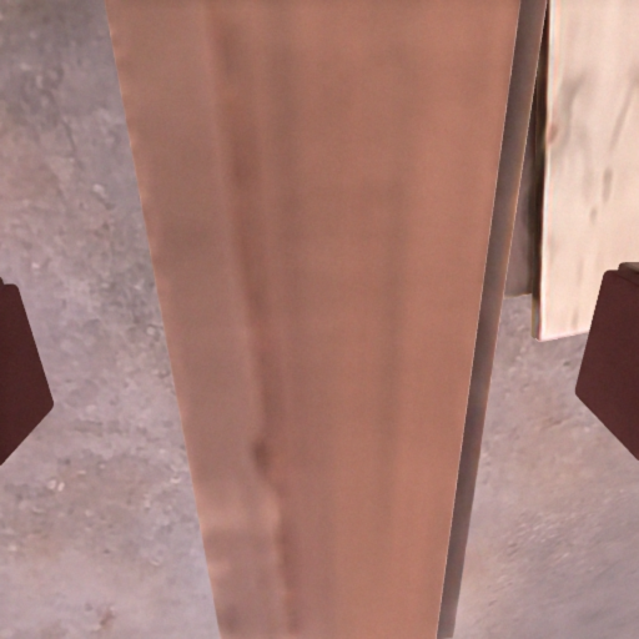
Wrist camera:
How far must the jaws travel forward to reach the level of the spot at <509, 179>?
Looks like 4.1 centimeters.
How far away from the fingertips is the spot at <116, 21>?
6.3 centimeters, roughly.
Figure out whether the spot at <509, 179> lies left or right of the hand.
Right for the spot at <509, 179>.
what in-plane offset gets the end effector aligned with the spot at <543, 46> in the wrist cam view
Go 13.3 centimeters right and 7.2 centimeters up.
How far should the fingers shift up or down, in the wrist frame, to be in line with the spot at <509, 179>?
Nudge it 2.1 centimeters up.
Suppose you drive the end effector forward by 13 centimeters. Would you still come up short of the spot at <543, 46>?
yes
